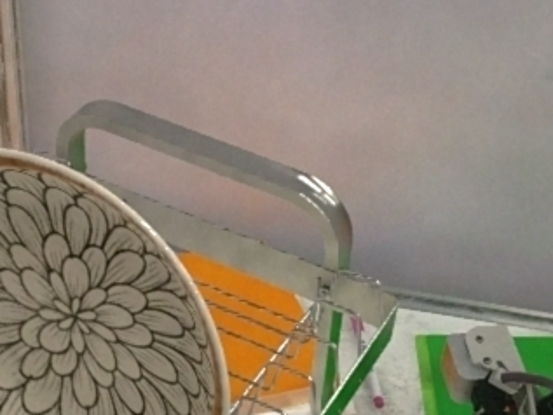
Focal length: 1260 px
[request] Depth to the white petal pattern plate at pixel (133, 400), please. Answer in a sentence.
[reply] It's about 65.2 centimeters away.
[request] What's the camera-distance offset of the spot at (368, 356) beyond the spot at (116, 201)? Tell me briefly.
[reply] 15.9 centimeters, approximately.
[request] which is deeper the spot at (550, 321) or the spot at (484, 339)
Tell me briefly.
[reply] the spot at (550, 321)
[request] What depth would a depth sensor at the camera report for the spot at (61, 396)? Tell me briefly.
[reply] About 67.5 centimeters.
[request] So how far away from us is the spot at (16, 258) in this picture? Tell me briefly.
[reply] Depth: 64.5 centimeters.
